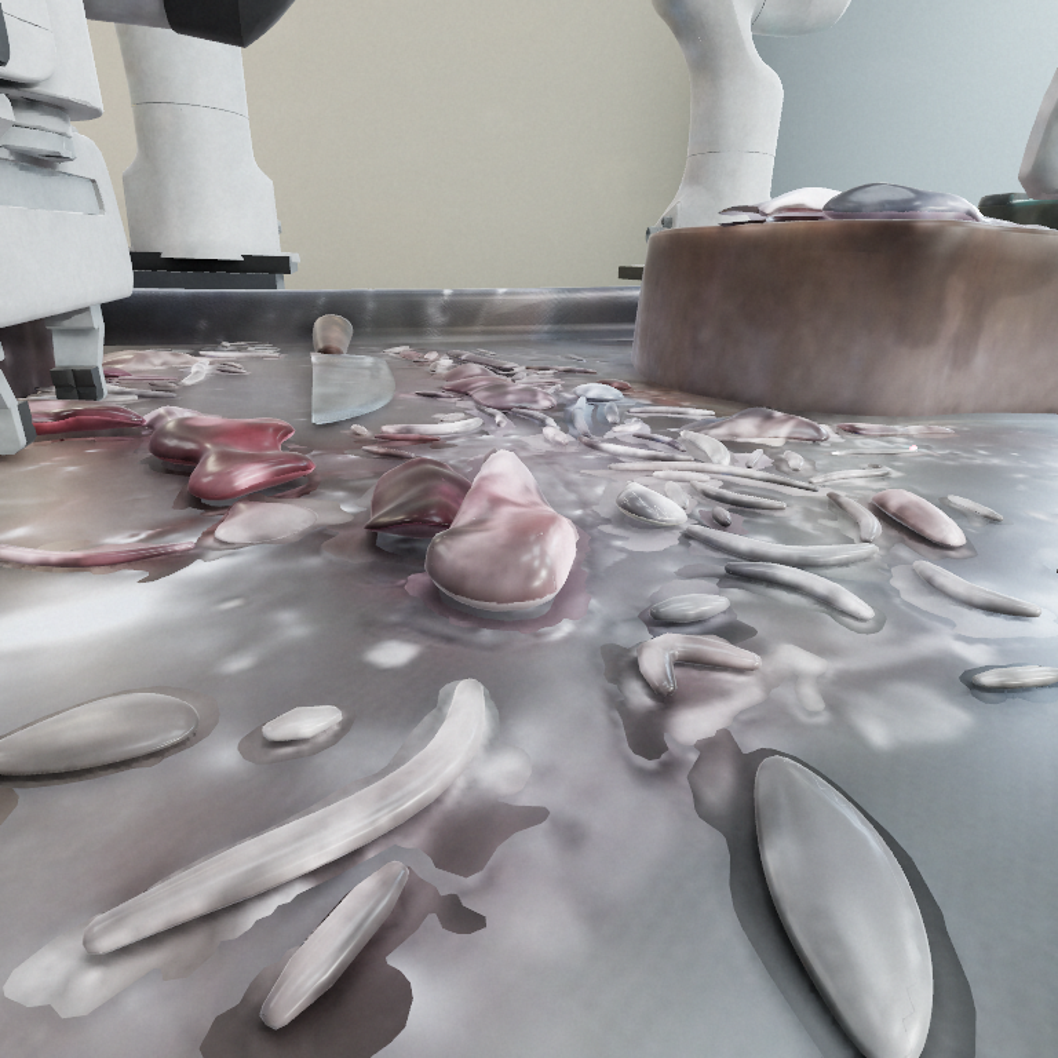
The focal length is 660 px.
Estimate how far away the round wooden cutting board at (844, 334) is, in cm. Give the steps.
Actual size ~ 10.3 cm
Edges: (844, 219), (844, 414)
Size in the image = 414 - 219 = 195 px
Distance = focal length * actual size / size in the image = 660 * 10.3 / 195 = 34.9 cm
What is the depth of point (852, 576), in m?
0.173
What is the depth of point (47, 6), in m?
0.225
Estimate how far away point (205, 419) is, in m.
0.256
